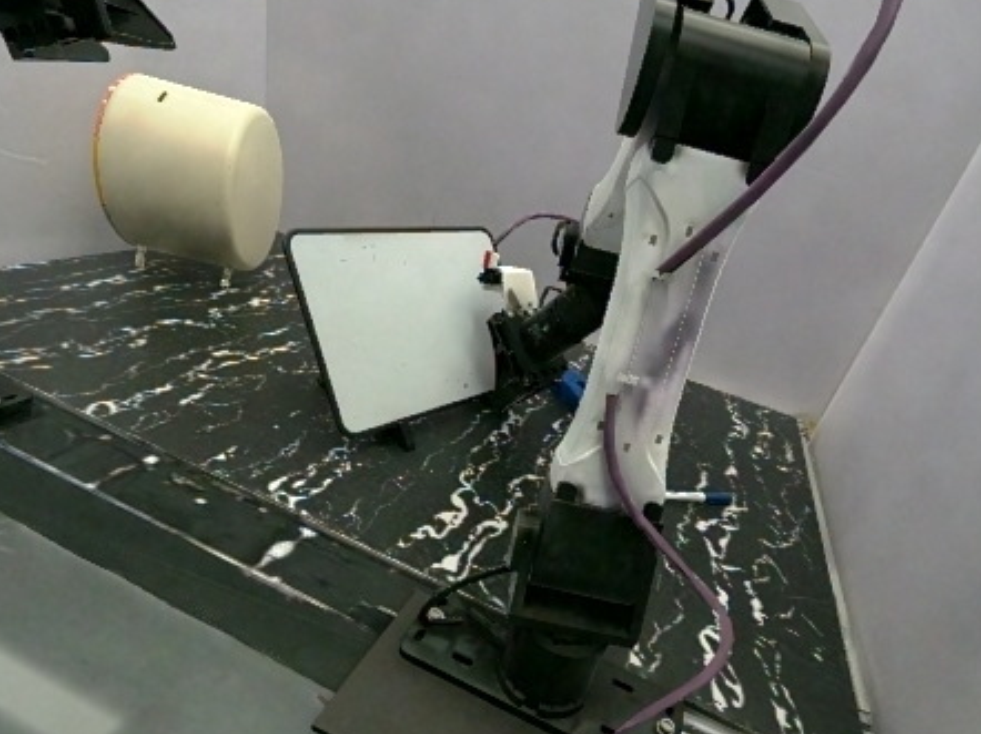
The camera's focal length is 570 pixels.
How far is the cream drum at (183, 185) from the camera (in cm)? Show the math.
Physical span ≈ 23.0 cm
Endpoints: (168, 254), (205, 91)
Apparent span = √((205 − 168)² + (254 − 91)²) = 167 px
Distance = focal length × physical span / apparent span = 570 × 23.0 / 167 = 78.5 cm
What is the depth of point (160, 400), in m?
0.59
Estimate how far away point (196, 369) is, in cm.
65.6
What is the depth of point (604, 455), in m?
0.32
